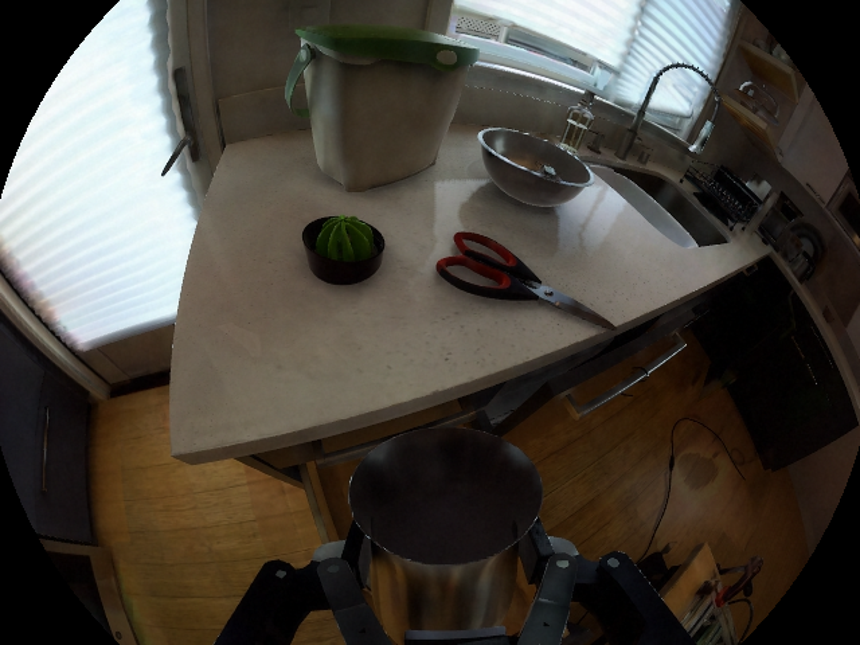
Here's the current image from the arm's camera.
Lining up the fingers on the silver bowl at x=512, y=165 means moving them 4.2 inches to the right and 10.6 inches up.
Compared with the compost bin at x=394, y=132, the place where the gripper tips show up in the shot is lower.
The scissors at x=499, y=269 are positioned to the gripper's right.
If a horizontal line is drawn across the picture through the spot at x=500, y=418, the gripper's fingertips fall below it.
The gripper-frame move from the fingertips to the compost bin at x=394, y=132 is 2.1 inches to the left, 11.9 inches up and 10.0 inches forward.
